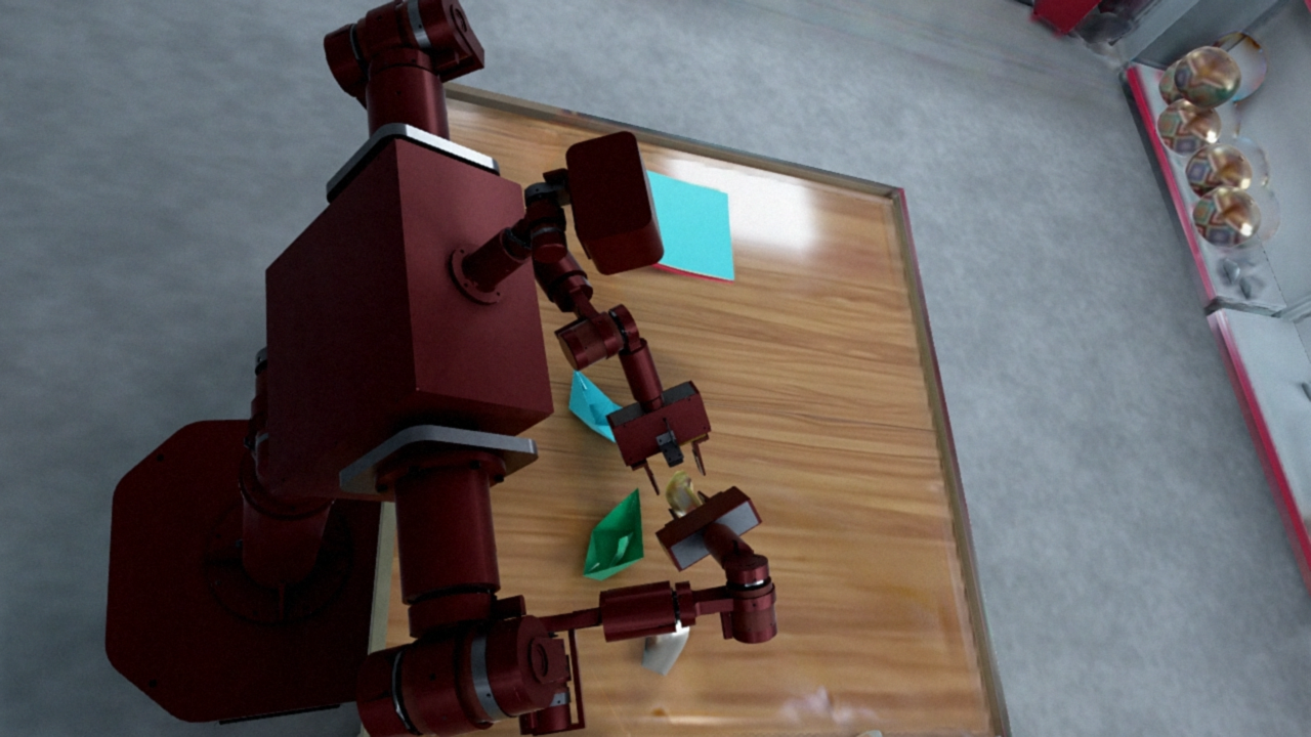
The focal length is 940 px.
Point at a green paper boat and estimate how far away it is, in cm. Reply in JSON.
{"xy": [624, 550], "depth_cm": 156.1}
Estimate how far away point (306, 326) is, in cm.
103.3
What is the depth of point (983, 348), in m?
3.073
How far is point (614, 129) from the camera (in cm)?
195.4
